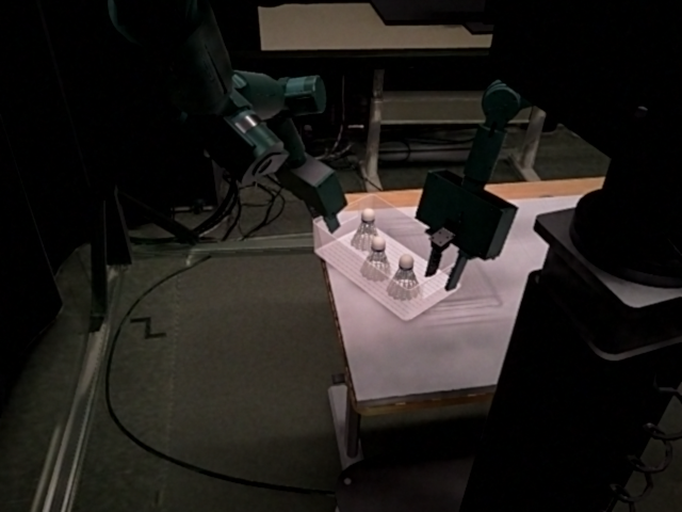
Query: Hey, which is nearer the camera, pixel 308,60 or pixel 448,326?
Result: pixel 448,326
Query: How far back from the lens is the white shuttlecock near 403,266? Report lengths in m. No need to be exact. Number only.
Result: 1.0
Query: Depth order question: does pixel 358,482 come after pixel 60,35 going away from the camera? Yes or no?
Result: no
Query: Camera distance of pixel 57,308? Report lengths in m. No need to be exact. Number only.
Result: 1.9
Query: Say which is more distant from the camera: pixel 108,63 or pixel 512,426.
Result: pixel 108,63
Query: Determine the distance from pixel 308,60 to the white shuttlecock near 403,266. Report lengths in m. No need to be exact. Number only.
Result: 1.0
